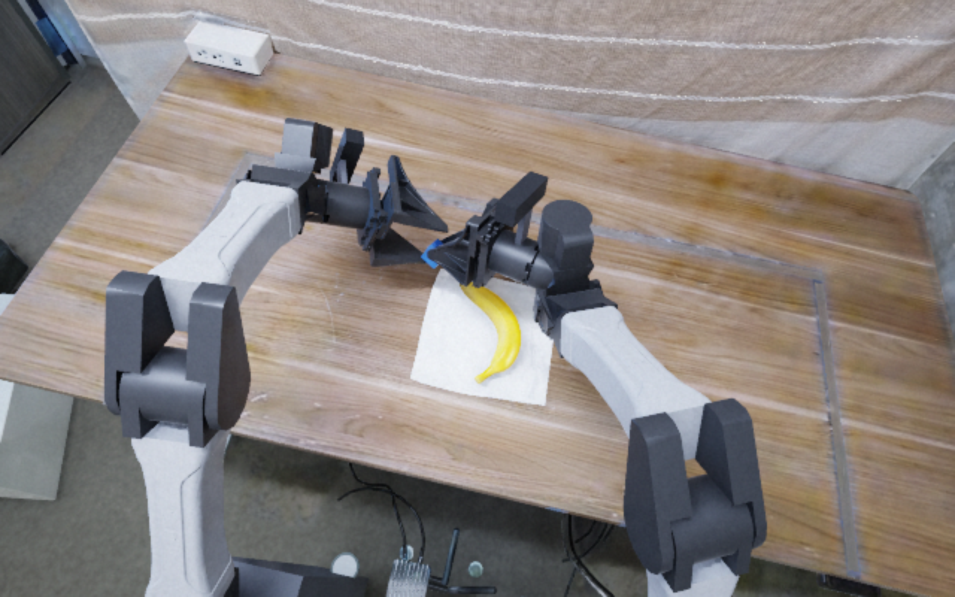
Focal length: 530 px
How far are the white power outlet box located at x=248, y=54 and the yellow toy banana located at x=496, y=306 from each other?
69.2 cm

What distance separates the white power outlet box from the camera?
101.4 cm

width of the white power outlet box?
8.3 cm

